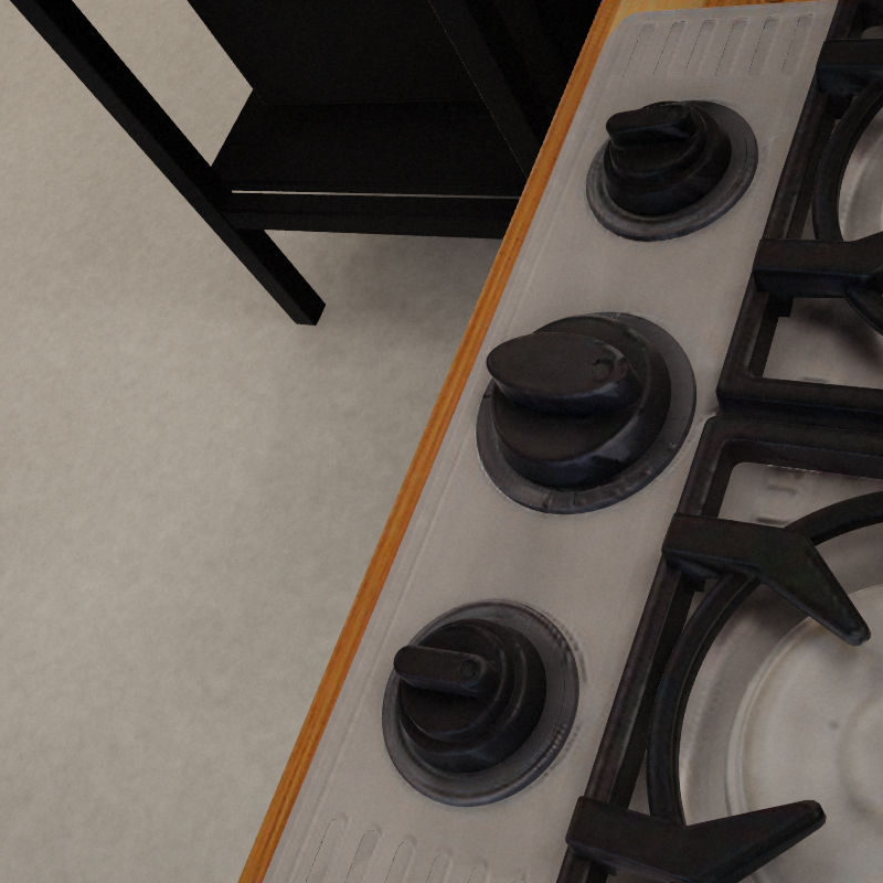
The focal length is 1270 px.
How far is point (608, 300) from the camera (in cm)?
34.2
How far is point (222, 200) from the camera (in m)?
1.052
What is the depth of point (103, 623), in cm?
109.5
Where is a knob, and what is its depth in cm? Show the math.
Position in the image: (466, 691)
Endpoints: (402, 728), (541, 658)
Apparent span = √((541 − 402)² + (728 − 658)²) = 156 px
Physical span ≈ 3.5 cm
Distance from the camera = focal length × physical span ÷ apparent span = 1270 × 3.5 ÷ 156 = 28.5 cm
